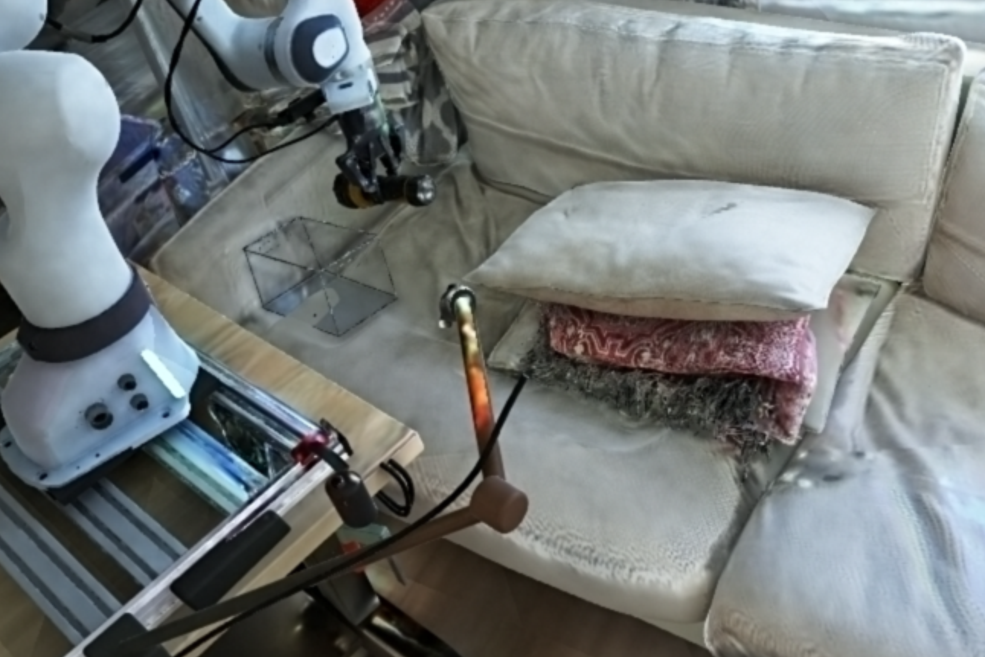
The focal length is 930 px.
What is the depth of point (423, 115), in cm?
184.6
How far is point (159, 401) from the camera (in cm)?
99.9
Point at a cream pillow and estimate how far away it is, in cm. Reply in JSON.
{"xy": [743, 275], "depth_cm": 126.8}
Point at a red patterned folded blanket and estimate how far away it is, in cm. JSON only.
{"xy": [776, 375], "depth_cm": 125.5}
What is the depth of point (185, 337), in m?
1.160
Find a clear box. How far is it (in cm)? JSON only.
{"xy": [343, 264], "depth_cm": 156.2}
